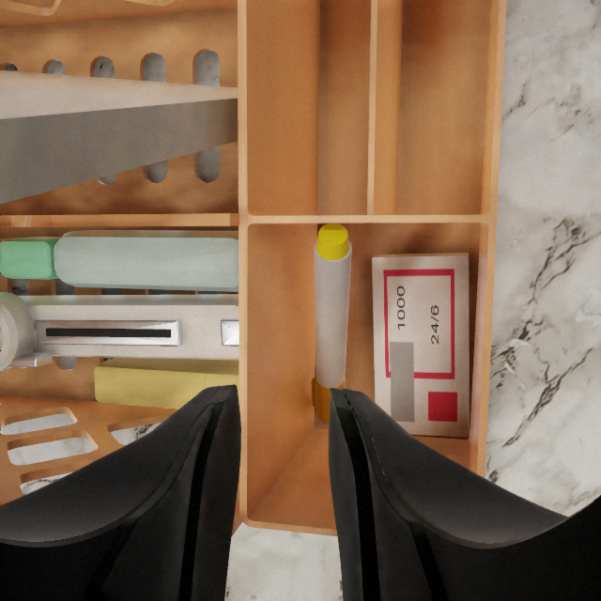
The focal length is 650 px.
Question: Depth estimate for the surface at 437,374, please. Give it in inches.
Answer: Approximately 8.6 inches.

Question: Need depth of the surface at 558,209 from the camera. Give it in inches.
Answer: Somewhere near 9.0 inches.

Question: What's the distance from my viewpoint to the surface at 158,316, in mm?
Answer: The camera is 237 millimeters from the surface at 158,316.

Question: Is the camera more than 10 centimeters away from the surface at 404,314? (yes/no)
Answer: Yes

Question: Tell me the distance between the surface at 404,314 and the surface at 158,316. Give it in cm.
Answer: I get 8.9 centimeters.

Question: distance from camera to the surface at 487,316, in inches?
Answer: Close to 5.9 inches.

